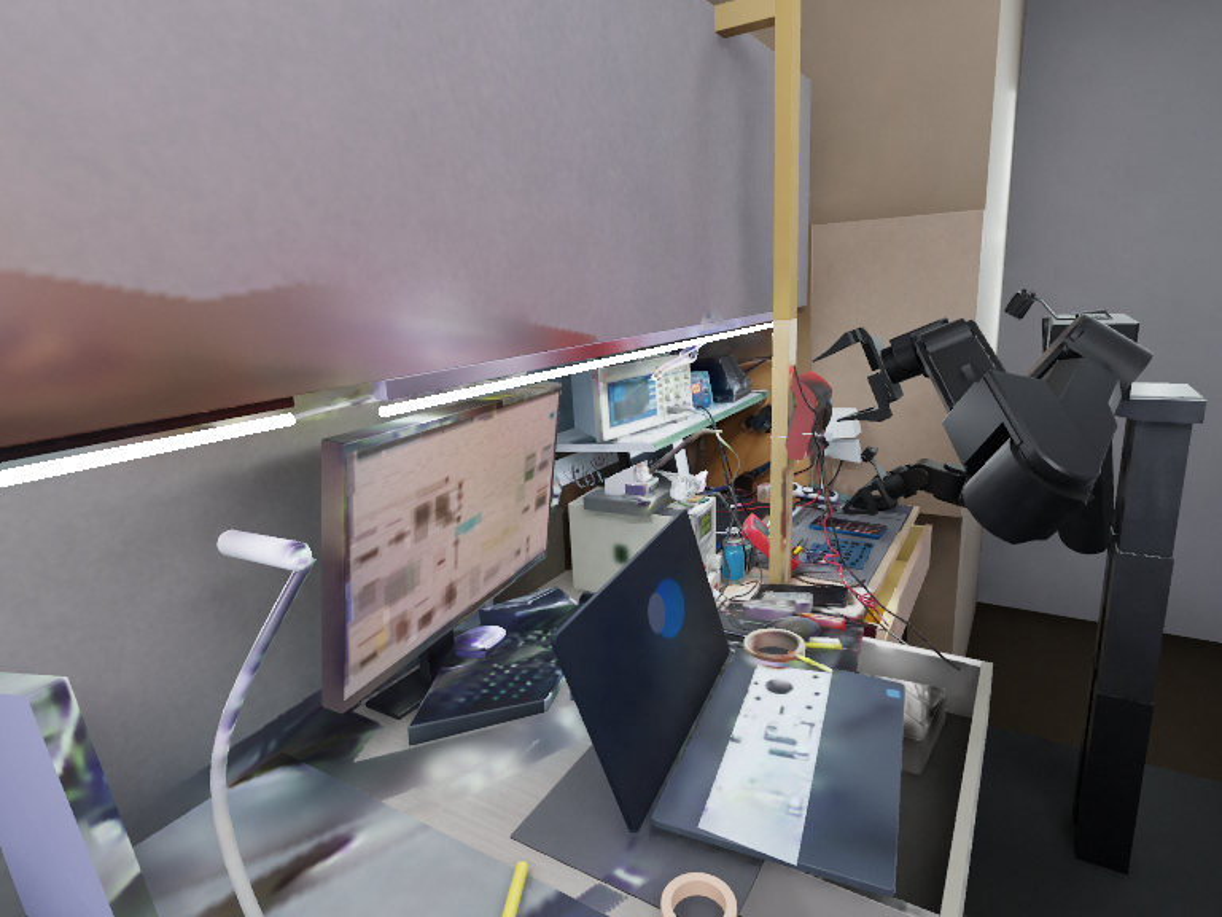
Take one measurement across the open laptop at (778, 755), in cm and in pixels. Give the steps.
Physical size: about 25.0 cm
Edges: (695, 730), (900, 792)
Apparent size = sqrt((900 - 695)^2 + (792 - 730)^2) = 214 px
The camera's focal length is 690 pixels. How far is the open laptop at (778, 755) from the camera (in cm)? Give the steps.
Depth = focal length * physical size / apparent size = 690 * 25.0 / 214 = 80.6 cm
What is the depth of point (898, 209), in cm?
168.6
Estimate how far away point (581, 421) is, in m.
1.36
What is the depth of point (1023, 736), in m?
1.64
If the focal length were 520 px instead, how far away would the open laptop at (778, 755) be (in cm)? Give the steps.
Depth = focal length * physical size / apparent size = 520 * 25.0 / 214 = 60.7 cm
